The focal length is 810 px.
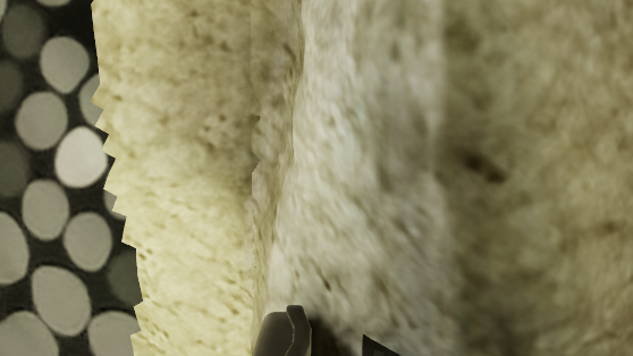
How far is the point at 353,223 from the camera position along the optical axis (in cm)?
11.0

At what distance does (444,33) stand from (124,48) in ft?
0.302

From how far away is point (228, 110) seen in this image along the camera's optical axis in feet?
0.534

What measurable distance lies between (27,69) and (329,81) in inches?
9.55

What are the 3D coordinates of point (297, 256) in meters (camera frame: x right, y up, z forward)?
(-0.003, -0.013, 0.131)

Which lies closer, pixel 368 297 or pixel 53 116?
pixel 368 297

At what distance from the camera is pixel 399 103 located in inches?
3.49

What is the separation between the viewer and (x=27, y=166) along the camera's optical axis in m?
0.322

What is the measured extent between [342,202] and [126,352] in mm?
244

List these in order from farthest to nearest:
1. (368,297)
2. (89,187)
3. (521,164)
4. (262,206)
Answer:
(89,187) > (262,206) > (368,297) > (521,164)

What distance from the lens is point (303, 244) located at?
0.128m

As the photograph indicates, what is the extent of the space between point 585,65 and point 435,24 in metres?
0.019

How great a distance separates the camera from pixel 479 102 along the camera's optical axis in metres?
0.083

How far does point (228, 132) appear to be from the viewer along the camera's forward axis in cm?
16.4

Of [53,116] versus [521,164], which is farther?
[53,116]

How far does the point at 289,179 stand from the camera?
13.9 cm

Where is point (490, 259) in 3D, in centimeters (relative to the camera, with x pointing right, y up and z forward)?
(1.9, -0.9, 8.9)

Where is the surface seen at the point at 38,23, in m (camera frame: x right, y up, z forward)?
(-0.108, 0.060, 0.319)

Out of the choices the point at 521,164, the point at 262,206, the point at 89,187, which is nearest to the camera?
the point at 521,164

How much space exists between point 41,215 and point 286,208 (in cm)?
21.1

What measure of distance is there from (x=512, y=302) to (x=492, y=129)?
0.020m

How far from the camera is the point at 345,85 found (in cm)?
10.2

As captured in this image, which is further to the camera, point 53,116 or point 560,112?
point 53,116
